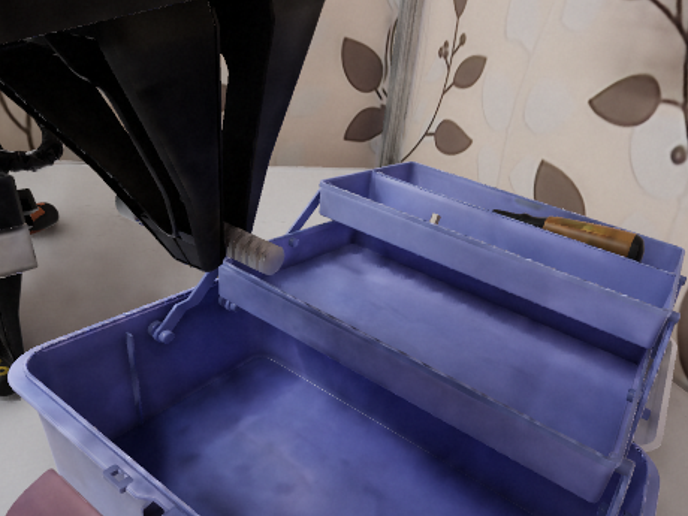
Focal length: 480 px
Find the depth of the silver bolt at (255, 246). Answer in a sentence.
The scene depth at the silver bolt at (255, 246) is 13.9 cm.
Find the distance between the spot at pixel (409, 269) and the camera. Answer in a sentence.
Along the camera's viewing axis, the spot at pixel (409, 269) is 35.3 cm out.
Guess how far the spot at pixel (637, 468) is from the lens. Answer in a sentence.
Seen from the camera, the spot at pixel (637, 468) lies at a depth of 20.4 cm.
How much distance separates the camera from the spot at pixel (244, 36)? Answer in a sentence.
The spot at pixel (244, 36) lies at roughly 10.6 cm from the camera.
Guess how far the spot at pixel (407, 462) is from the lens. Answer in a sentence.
From the lens, the spot at pixel (407, 462) is about 28.4 cm away.
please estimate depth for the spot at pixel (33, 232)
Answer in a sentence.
Seen from the camera, the spot at pixel (33, 232) lies at a depth of 50.7 cm.
